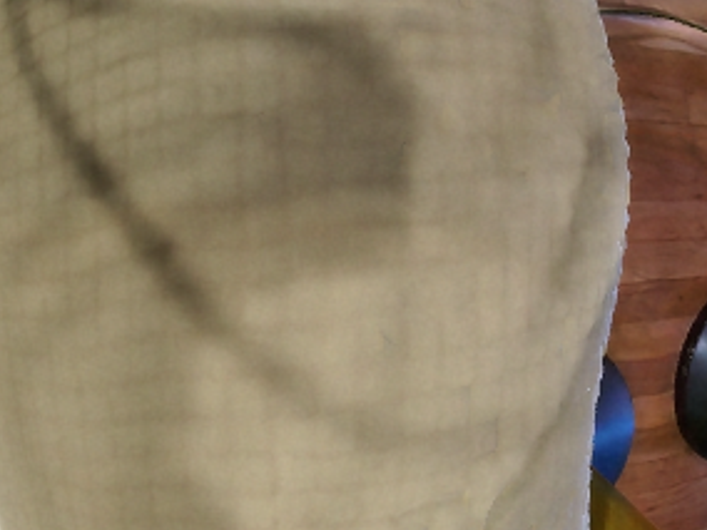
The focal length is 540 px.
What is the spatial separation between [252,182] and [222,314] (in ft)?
0.070

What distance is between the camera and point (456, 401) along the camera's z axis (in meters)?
0.089

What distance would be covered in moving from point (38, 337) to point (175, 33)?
0.199 ft

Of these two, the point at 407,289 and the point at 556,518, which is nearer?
the point at 407,289

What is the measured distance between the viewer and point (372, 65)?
8.7 centimetres

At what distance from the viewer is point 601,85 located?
0.120 meters

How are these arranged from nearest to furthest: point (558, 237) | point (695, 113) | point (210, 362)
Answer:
point (210, 362)
point (558, 237)
point (695, 113)

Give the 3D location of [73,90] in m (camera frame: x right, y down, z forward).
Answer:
(-0.050, -0.033, 0.086)

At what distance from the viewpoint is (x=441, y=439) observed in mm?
89

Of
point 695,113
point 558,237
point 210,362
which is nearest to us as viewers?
point 210,362

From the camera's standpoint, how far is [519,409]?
0.098 m

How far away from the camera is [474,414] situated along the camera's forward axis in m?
0.092

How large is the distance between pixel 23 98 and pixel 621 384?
872 mm

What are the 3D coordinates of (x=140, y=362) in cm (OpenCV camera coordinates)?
(-3.5, 1.6, 8.4)

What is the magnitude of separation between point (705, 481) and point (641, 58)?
0.776m

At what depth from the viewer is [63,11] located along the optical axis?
0.088 meters

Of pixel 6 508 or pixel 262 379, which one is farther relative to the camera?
pixel 6 508

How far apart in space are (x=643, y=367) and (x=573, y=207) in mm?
843

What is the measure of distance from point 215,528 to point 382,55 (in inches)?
3.39

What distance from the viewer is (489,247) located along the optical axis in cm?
9.4

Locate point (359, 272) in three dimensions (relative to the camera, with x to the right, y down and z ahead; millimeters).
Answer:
(1, 1, 85)

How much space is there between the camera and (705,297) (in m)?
0.806
